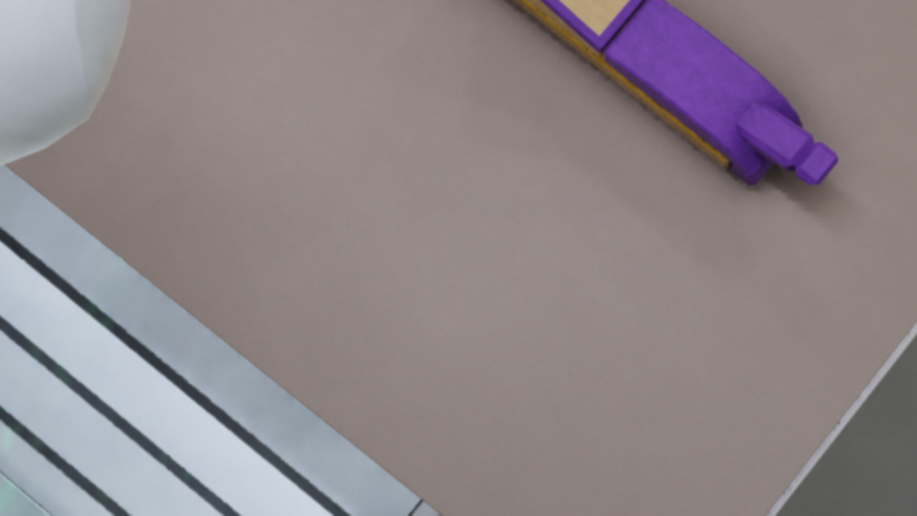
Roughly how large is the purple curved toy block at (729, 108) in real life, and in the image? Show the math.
Physical size ≈ 9.7 cm
Edges: (629, 21), (817, 184)
Size in pixels = √((817 - 629)² + (184 - 21)²) = 249 px
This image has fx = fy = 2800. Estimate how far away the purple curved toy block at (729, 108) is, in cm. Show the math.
Depth = focal length × physical size / size in pixels = 2800 × 9.7 / 249 = 109.1 cm
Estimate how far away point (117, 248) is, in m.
1.110
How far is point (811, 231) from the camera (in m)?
1.102
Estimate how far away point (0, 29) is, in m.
0.586
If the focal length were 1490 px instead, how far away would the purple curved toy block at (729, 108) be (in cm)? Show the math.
Depth = focal length × physical size / size in pixels = 1490 × 9.7 / 249 = 58.0 cm
